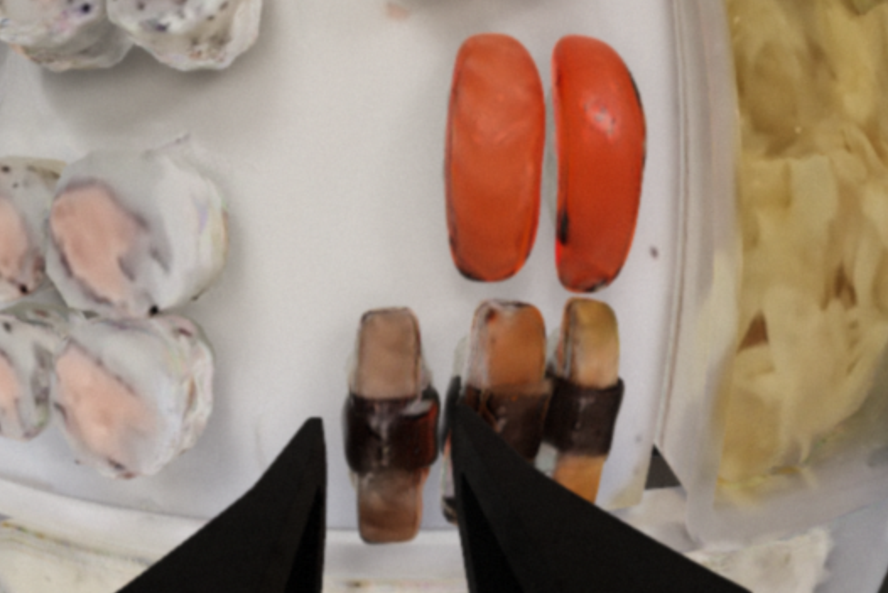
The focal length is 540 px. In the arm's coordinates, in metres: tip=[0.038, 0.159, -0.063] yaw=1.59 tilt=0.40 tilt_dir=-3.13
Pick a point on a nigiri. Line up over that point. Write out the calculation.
Nigiri: at (373, 438)
Going straight down, the gripper lands at: (386, 416)
Offset right in the image ~ -0.002 m
Offset up in the image ~ -0.005 m
Image right, in the arm's axes = (cos(yaw), sin(yaw)) = (cos(1.59), sin(1.59)) = (-0.019, 1.000)
Image up, in the arm's axes = (-sin(yaw), cos(yaw)) = (-1.000, -0.019)
Move = offset right * image right + offset up * image up = -0.002 * (-0.019, 1.000) + (-0.005) * (-1.000, -0.019) = (0.005, -0.002) m
New position = tip + move = (0.038, 0.159) + (0.005, -0.002) = (0.043, 0.157) m
Distance to move = sqrt(0.005**2 + (-0.002)**2) = 0.005 m
Lined up before the move (within 0.02 m)? 0.005 < 0.02, so yes
